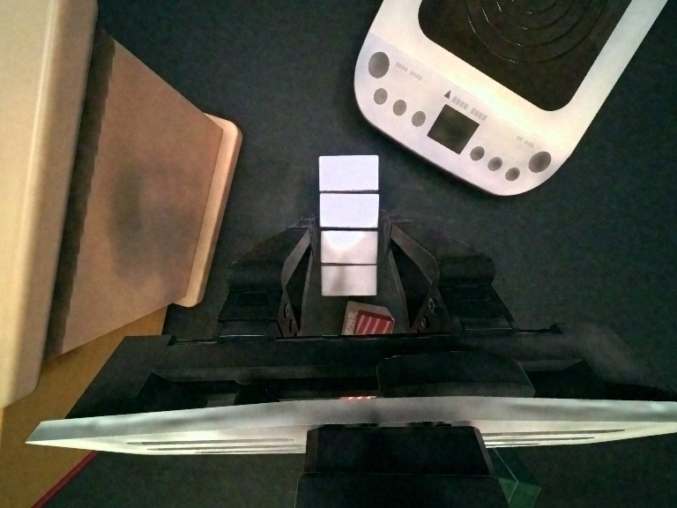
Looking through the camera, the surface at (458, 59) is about 13 cm away.
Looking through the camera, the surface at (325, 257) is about 14 cm away.
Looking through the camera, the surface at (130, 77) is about 9 cm away.
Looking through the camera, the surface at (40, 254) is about 7 cm away.
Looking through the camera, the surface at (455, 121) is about 14 cm away.
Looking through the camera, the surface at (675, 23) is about 16 cm away.
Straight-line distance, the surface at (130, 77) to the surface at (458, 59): 17 cm.
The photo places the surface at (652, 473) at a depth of 21 cm.
